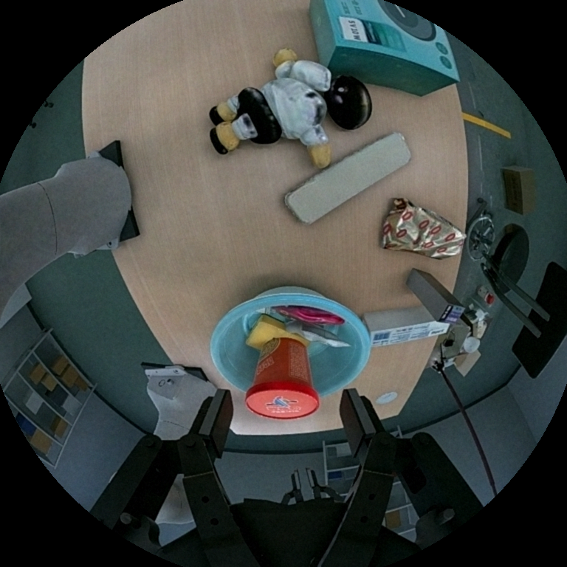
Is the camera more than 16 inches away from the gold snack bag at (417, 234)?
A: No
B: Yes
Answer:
A
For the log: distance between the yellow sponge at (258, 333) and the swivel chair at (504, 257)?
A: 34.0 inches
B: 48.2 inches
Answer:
A
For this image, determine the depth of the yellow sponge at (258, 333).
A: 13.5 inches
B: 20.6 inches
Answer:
A
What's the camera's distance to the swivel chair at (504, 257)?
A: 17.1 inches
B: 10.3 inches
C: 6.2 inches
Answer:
A
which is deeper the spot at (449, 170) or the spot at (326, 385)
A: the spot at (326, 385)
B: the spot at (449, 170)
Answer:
A
